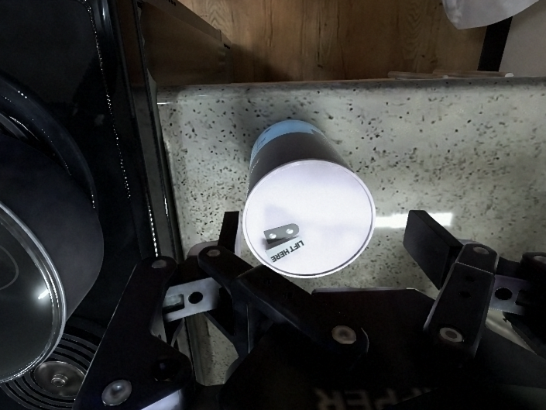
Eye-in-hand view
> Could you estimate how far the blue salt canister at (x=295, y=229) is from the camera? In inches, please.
It's 8.1 in away.
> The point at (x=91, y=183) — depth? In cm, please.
I'd estimate 27.7 cm.
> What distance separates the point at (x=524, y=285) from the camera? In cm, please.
It's roughly 11.1 cm from the lens.
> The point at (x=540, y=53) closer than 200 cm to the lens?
Yes
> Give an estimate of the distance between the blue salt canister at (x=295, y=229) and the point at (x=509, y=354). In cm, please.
13.6 cm
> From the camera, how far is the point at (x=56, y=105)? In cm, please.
Roughly 25.4 cm from the viewpoint.
